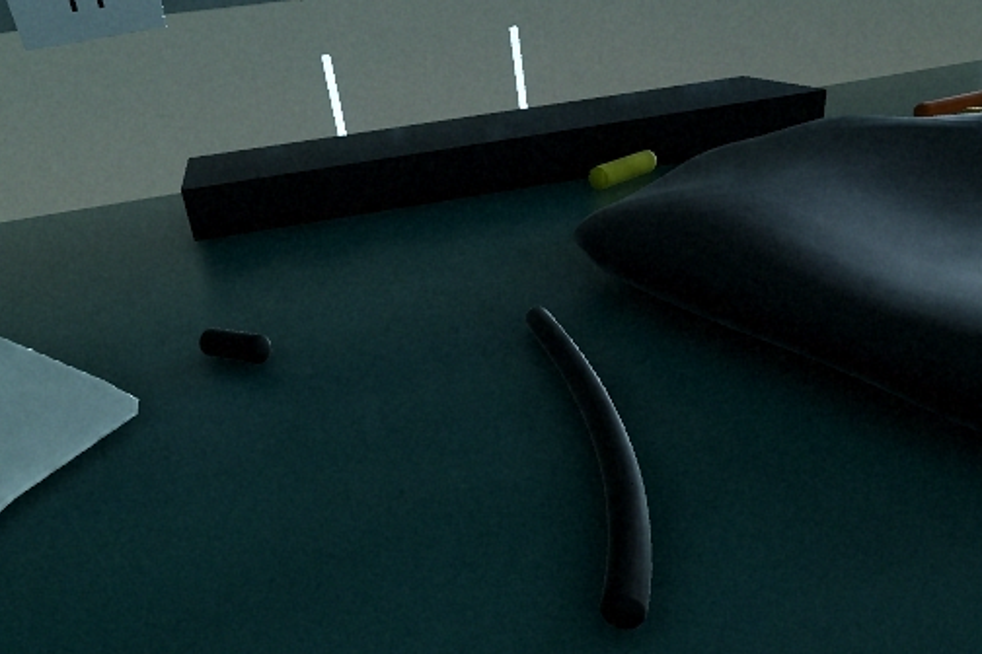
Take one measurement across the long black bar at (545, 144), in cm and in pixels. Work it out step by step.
Actual span ≈ 36.1 cm
Endpoints: (183, 200), (825, 102)
Apparent span = √((825 - 183)² + (200 - 102)²) = 649 px
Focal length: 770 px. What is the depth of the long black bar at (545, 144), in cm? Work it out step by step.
Distance from the camera = focal length · actual span / apparent span = 770 · 36.1 / 649 = 42.8 cm
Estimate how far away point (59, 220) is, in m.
0.516
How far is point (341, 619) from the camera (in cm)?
14.4
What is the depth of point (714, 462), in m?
0.174
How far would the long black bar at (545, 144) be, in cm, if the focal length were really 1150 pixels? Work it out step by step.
Distance from the camera = focal length · actual span / apparent span = 1150 · 36.1 / 649 = 64.0 cm
